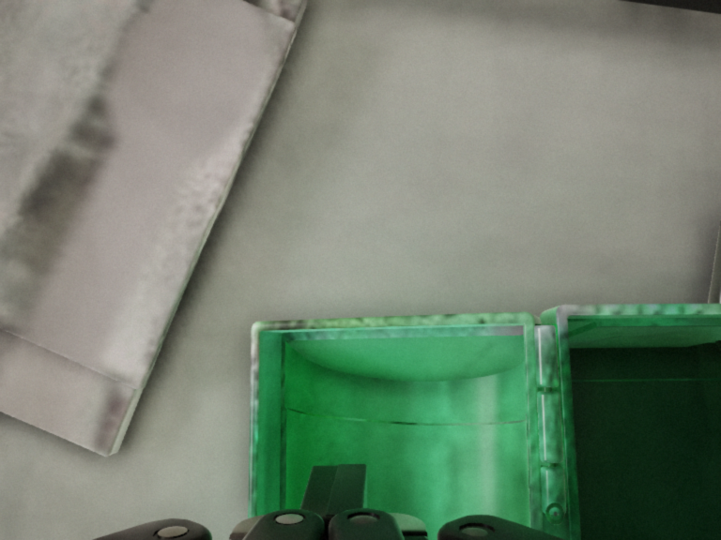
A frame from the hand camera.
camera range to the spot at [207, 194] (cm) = 20
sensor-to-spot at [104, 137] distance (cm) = 20
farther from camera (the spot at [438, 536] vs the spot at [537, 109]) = spot at [537, 109]
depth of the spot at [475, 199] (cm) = 21
